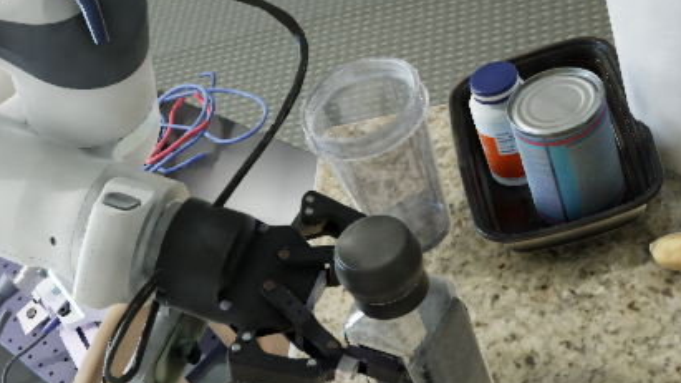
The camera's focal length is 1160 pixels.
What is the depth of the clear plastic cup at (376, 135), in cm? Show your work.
Real span ≈ 17.6 cm
Opposite edges: (339, 66), (437, 245)
Apparent span = √((437 − 339)² + (245 − 66)²) = 204 px
Depth = focal length × real span ÷ apparent span = 1160 × 17.6 ÷ 204 = 100.1 cm
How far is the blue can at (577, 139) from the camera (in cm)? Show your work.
Real span ≈ 7.1 cm
Opposite edges: (522, 157), (612, 129)
Apparent span = √((612 − 522)² + (157 − 129)²) = 94 px
Depth = focal length × real span ÷ apparent span = 1160 × 7.1 ÷ 94 = 87.6 cm
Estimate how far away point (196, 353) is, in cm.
82.6
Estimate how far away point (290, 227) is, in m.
0.767
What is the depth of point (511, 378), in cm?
89.3
